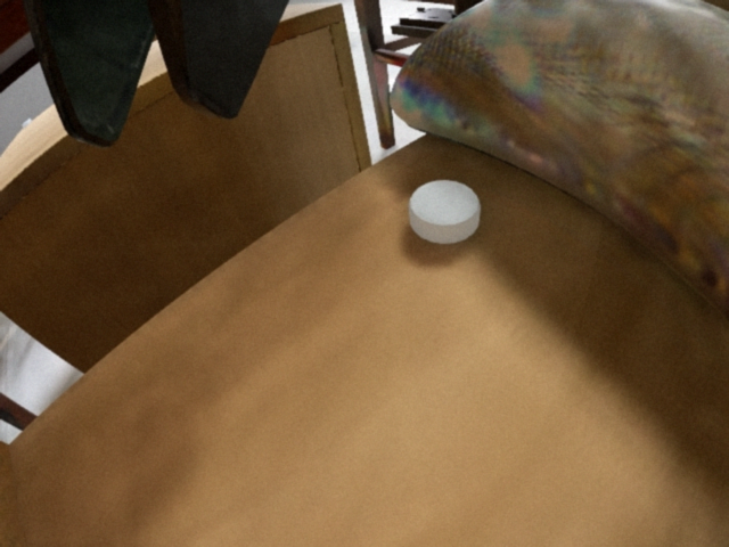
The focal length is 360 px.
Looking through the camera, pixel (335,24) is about 9.8 inches away.
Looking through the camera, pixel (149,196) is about 9.6 inches away.
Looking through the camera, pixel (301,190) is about 13.4 inches away.
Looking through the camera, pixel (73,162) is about 7.4 inches away.
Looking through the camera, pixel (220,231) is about 12.2 inches away.
